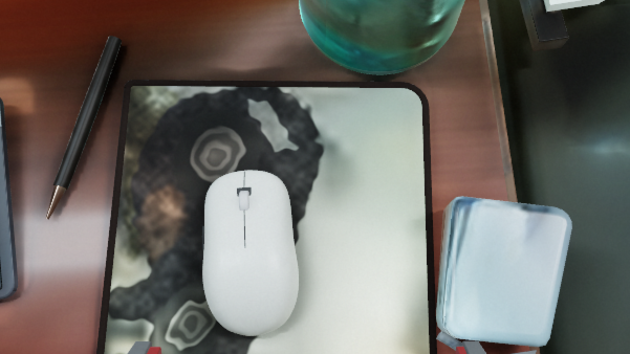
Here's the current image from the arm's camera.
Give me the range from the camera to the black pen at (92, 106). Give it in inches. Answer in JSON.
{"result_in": 17.6}
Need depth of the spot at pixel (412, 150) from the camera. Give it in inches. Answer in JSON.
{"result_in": 17.5}
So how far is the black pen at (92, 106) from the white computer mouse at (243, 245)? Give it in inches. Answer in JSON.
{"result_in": 5.8}
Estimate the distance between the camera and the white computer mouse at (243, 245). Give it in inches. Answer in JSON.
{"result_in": 15.5}
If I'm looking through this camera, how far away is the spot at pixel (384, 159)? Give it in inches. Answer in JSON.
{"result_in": 17.4}
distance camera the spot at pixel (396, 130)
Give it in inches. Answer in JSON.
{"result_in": 17.6}
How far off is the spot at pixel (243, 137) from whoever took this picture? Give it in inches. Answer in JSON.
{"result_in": 17.6}
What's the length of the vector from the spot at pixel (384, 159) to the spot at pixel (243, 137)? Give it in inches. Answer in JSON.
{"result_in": 3.7}
